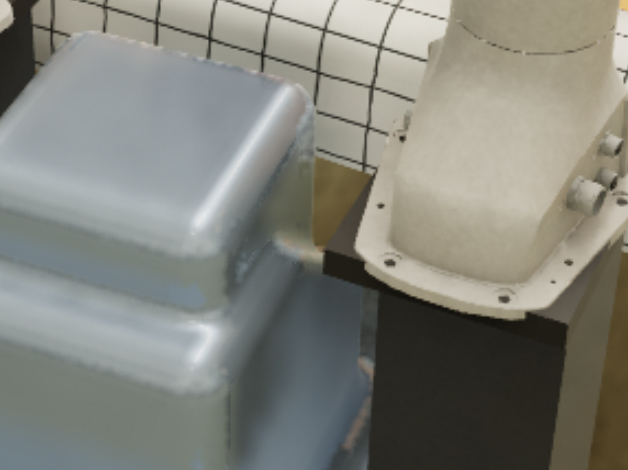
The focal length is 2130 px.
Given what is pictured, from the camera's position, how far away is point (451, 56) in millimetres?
1404

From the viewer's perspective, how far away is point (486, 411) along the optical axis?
61.33 inches

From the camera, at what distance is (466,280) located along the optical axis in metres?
1.396

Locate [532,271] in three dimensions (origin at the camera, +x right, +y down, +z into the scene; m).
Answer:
(0.142, 0.023, 1.397)

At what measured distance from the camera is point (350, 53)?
65.91 inches

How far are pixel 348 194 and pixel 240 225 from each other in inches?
46.93

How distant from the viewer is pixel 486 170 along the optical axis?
4.510 feet

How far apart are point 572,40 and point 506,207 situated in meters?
0.115

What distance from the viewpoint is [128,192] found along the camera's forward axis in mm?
1445

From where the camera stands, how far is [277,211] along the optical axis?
1520mm

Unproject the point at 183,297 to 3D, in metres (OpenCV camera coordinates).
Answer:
(-0.089, 0.043, 1.448)

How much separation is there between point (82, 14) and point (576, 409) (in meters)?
0.518

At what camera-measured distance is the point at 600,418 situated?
2.361 metres

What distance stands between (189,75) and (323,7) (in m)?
0.176

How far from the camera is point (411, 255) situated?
4.621ft

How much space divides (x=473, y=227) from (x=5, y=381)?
0.355m

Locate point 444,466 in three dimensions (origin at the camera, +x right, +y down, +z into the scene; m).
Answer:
(0.098, 0.173, 1.612)
